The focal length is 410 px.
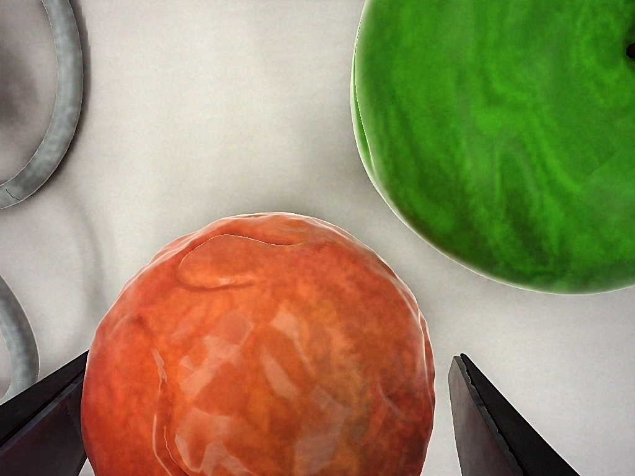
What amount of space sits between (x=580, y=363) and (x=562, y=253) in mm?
97

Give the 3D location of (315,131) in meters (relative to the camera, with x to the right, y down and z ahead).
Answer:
(-0.001, -0.033, 0.125)

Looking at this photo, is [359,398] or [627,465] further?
[627,465]

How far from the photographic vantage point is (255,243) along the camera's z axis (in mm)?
76

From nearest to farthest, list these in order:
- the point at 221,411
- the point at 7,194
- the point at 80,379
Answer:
the point at 221,411 < the point at 80,379 < the point at 7,194

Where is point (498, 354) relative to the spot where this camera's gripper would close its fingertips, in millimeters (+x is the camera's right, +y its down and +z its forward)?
(71, 8, 26)

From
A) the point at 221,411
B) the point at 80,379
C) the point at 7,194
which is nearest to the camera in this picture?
the point at 221,411

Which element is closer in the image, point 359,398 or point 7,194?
point 359,398

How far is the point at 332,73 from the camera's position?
0.402ft

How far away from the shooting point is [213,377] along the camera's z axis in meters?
0.061

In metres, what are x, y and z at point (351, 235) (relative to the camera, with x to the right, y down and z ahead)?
(0.008, 0.000, 0.092)

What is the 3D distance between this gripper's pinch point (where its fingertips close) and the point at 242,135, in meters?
0.065

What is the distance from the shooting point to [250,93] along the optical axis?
0.124 metres

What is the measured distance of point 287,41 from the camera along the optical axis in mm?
121

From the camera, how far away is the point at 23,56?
124 millimetres

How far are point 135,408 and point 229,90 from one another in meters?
0.094

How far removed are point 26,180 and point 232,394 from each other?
0.107 meters

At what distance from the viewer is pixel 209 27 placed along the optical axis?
121mm

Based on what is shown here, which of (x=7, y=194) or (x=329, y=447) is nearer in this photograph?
(x=329, y=447)

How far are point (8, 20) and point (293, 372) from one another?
13.8 centimetres

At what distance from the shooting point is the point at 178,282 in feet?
0.236

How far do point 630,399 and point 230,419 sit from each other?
0.142m

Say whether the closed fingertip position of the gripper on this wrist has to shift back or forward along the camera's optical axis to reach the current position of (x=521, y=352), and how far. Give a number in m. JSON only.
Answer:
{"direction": "forward", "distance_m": 0.026}

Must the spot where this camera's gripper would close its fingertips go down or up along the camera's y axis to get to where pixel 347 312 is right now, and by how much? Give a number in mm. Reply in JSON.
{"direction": "up", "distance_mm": 18}

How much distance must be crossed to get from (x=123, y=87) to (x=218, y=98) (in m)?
0.029

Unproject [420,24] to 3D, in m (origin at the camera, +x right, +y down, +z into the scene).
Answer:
(0.015, -0.031, 0.059)

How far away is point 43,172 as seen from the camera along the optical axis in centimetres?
12.4
